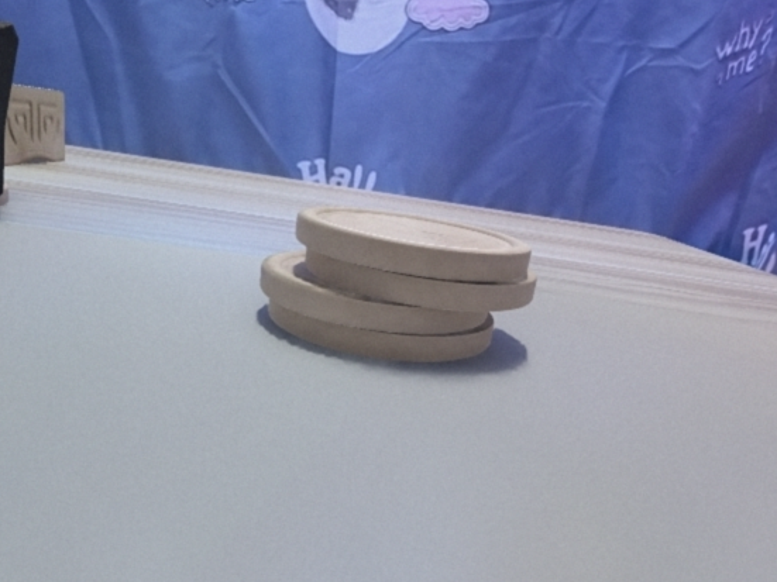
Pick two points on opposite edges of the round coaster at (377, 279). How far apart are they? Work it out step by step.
Actual size ≈ 7.0 cm
Edges: (311, 272), (534, 293)
Apparent size = √((534 - 311)² + (293 - 272)²) = 224 px
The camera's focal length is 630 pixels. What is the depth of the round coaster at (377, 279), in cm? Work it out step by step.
Distance = focal length · actual size / apparent size = 630 · 7.0 / 224 = 19.7 cm
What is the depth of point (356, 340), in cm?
18.7
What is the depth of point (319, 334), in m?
0.190
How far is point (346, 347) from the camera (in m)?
0.188
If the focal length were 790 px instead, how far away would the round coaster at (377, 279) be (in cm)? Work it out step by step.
Distance = focal length · actual size / apparent size = 790 · 7.0 / 224 = 24.7 cm
